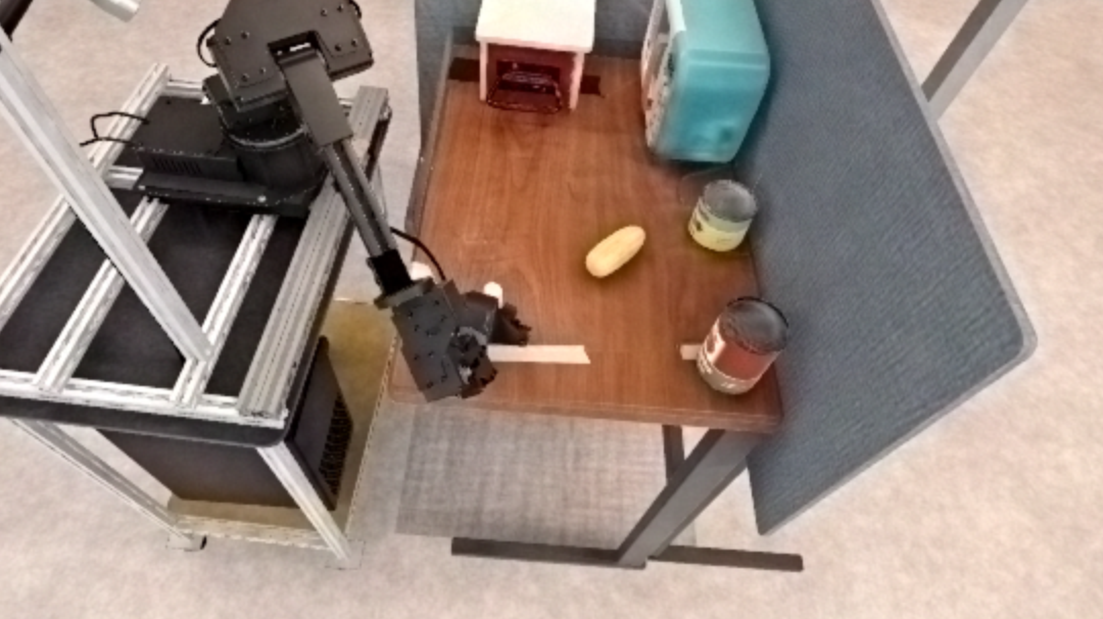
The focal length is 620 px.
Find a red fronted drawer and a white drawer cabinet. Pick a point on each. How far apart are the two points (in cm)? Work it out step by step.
Red fronted drawer: at (546, 86), depth ≈ 83.5 cm
White drawer cabinet: at (505, 19), depth ≈ 81.1 cm
Offset across the image ≈ 9.6 cm
Depth offset = 83.5 − 81.1 = 2.4 cm
Distance = √(offset across the image² + depth offset²) = √(9.6² + 2.4²) = 9.9 cm
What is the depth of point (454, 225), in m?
0.743
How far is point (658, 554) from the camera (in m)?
1.159
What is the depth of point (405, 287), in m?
0.469
